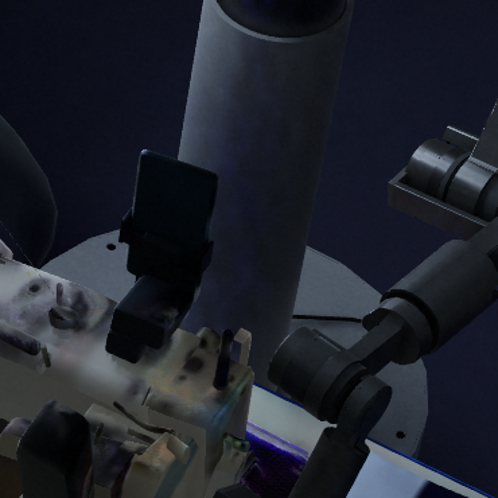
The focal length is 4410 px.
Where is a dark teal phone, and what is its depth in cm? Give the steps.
Location: (172, 201)
Endpoints: (134, 192), (212, 218)
Apparent size = sqrt((212 - 134)**2 + (218 - 192)**2) = 82 px
True size ~ 7.8 cm
Distance from the camera = focal length * true size / apparent size = 4410 * 7.8 / 82 = 419.5 cm
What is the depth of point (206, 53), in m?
4.73
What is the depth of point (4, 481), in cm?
436.9
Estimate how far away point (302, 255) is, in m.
4.95
